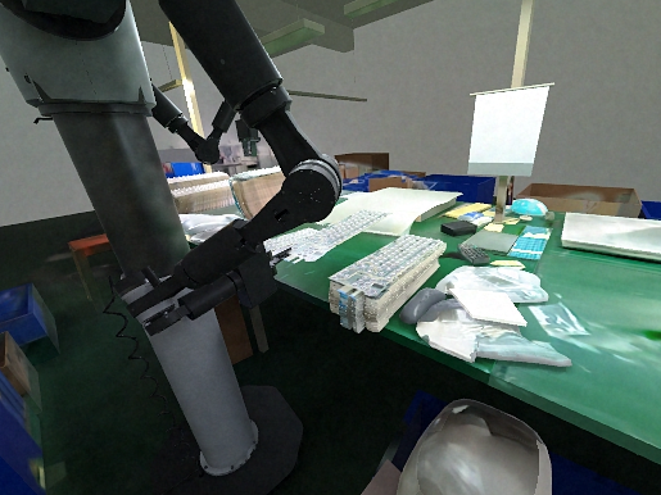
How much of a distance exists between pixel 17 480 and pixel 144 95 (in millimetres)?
1294

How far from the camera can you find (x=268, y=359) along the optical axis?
154.5cm

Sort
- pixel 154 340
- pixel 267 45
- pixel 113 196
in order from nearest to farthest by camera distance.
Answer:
1. pixel 113 196
2. pixel 154 340
3. pixel 267 45

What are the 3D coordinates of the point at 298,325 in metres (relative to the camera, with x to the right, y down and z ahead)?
(-0.187, 0.529, 1.806)

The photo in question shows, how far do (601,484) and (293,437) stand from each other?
3.171 feet

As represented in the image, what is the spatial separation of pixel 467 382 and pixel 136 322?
219.8cm

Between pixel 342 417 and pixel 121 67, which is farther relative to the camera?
pixel 342 417

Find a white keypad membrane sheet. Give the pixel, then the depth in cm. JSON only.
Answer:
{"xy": [320, 246], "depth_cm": 67.1}

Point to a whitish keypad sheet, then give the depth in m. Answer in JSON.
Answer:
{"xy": [384, 269], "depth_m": 0.598}

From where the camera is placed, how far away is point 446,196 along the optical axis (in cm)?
129.9

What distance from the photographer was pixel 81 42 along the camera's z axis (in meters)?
0.53

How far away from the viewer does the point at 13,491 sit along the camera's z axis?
0.97 m

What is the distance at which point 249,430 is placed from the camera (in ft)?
3.48

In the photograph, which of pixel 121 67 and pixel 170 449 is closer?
pixel 121 67

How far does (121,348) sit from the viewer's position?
1.81 metres

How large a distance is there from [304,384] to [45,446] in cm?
108.3

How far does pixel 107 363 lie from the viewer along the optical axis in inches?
66.47

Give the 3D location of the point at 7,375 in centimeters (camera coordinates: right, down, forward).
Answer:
(-138.7, 56.7, 132.3)

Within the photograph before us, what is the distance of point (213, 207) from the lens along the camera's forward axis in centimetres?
172.6
